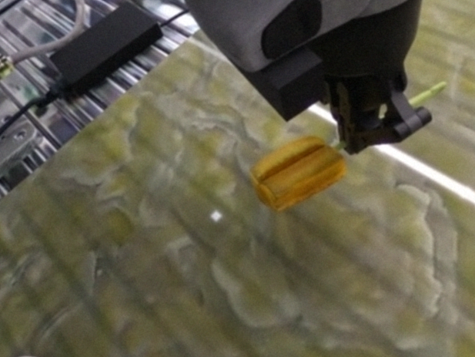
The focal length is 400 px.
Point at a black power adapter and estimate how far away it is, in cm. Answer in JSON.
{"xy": [119, 45], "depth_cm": 55.7}
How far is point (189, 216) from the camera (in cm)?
41.7
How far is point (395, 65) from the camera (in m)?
0.232
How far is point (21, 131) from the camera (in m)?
0.527
